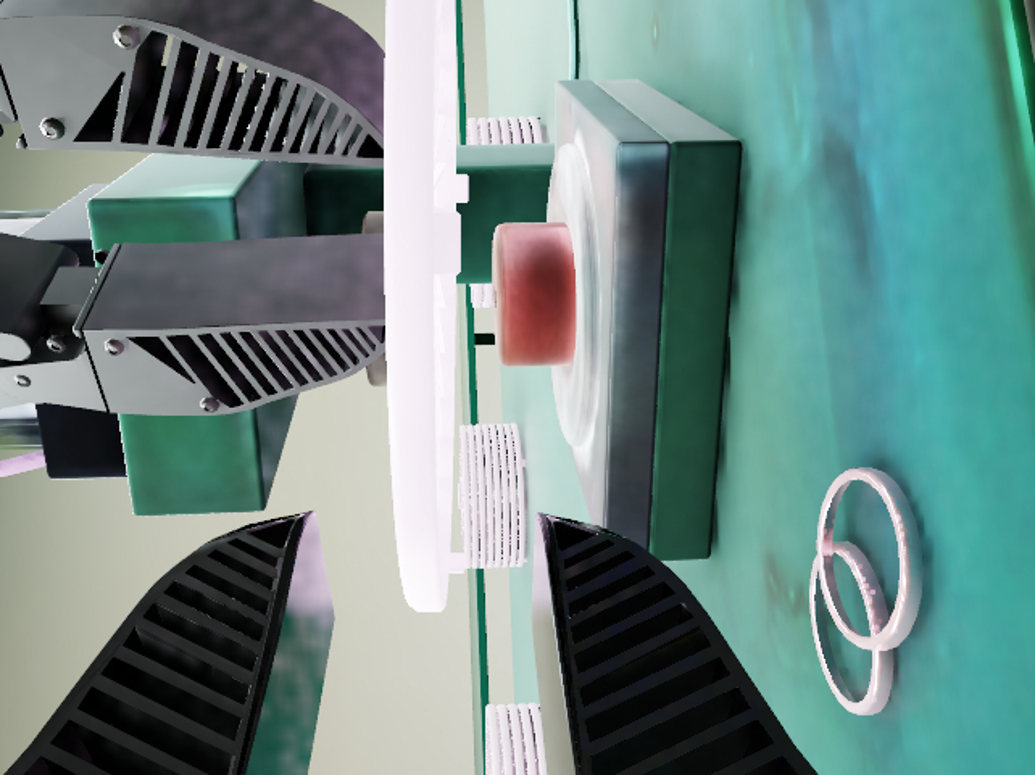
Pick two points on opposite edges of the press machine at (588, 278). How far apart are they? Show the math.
Actual span ≈ 13.1 cm
Edge pixels: (574, 465), (604, 80)
Apparent span = √((604 − 574)² + (465 − 80)²) = 386 px
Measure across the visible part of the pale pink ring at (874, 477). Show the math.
Actual span ≈ 3.1 cm
Edge pixels: (870, 467), (870, 649)
Apparent span = 649 − 467 = 182 px
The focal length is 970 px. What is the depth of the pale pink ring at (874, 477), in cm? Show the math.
Distance = focal length × actual span ÷ apparent span = 970 × 3.1 ÷ 182 = 16.5 cm
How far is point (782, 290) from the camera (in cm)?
22.2
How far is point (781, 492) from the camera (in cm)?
22.7
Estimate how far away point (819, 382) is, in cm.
20.2
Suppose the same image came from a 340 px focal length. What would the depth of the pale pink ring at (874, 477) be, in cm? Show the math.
Distance = focal length × actual span ÷ apparent span = 340 × 3.1 ÷ 182 = 5.8 cm
